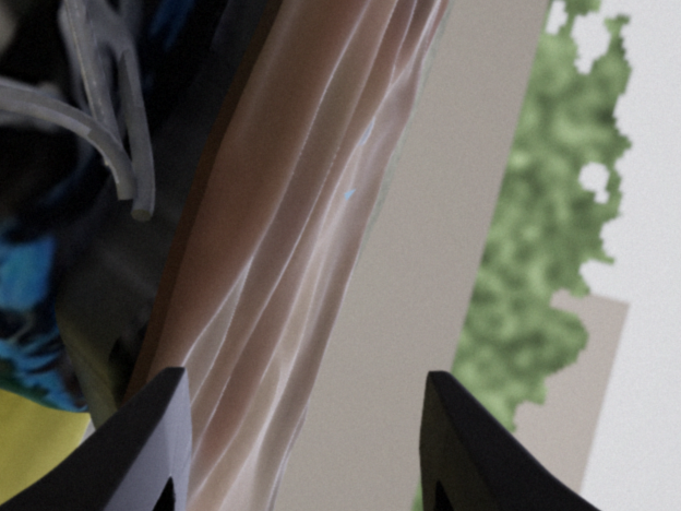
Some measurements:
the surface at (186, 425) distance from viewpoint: 11 centimeters
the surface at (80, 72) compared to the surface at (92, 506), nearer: the surface at (92, 506)
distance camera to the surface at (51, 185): 20 centimeters
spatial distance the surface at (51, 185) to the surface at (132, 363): 5 centimeters
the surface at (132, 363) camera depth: 20 centimeters
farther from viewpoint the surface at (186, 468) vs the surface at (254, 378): the surface at (254, 378)
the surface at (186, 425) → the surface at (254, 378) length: 16 centimeters
